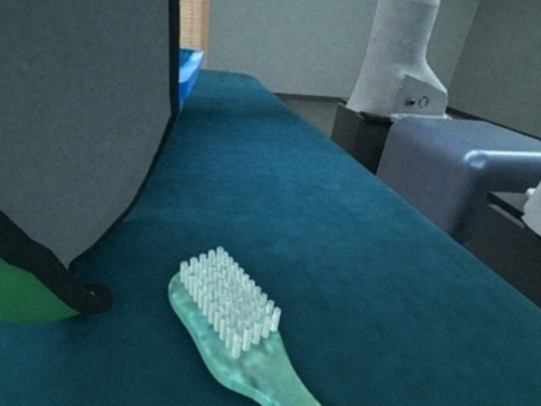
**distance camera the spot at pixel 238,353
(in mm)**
152 millimeters.

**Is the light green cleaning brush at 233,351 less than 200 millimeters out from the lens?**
Yes.

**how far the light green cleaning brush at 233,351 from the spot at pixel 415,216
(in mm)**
236 millimeters.

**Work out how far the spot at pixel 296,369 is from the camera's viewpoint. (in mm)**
163 millimeters.

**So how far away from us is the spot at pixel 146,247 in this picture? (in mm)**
229 millimeters.

